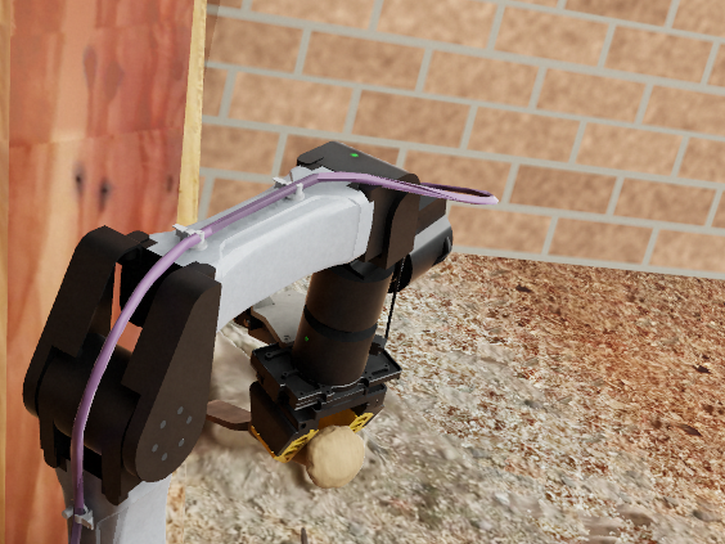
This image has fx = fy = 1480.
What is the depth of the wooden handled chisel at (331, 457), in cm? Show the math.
True size ≈ 4.8 cm
Edges: (312, 479), (354, 433)
Size in pixels = √((354 - 312)² + (479 - 433)²) = 62 px
Depth = focal length · true size / size in pixels = 1480 · 4.8 / 62 = 114.6 cm
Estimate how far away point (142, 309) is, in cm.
89.5
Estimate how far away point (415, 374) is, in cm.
236.5
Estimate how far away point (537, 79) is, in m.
2.85
